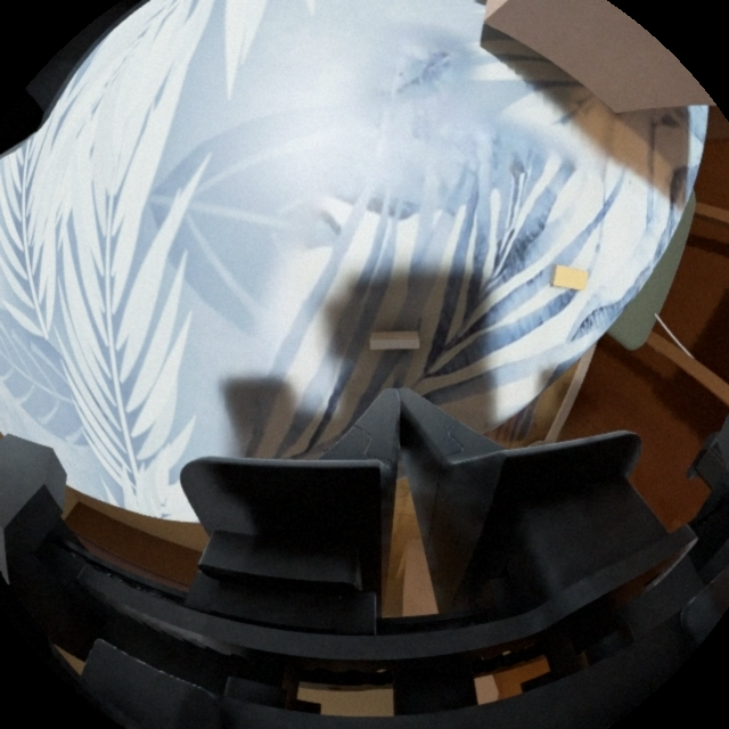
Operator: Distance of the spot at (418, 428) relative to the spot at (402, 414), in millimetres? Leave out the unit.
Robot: 18
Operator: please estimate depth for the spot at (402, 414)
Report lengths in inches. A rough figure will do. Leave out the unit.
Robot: 4
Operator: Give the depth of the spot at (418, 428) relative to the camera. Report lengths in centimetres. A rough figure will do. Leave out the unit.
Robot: 7
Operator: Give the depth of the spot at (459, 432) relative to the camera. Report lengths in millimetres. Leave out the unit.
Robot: 66
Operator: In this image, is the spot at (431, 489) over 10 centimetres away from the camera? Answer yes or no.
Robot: no
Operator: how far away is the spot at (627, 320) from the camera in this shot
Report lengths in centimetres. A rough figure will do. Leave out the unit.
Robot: 42
